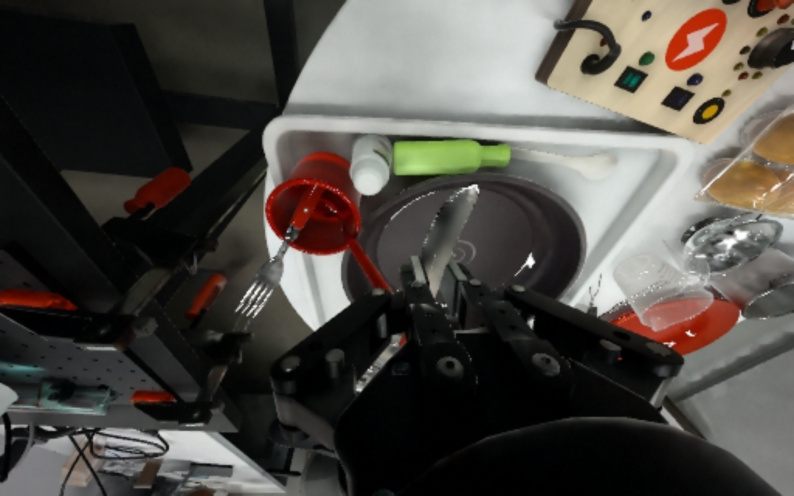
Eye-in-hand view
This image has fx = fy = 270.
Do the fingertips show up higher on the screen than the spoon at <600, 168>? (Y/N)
N
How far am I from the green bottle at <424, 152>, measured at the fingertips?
137 millimetres
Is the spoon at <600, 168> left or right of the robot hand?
right
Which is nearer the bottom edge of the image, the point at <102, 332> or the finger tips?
the point at <102, 332>
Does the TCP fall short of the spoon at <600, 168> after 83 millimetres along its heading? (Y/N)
Y
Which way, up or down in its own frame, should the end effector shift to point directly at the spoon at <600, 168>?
up
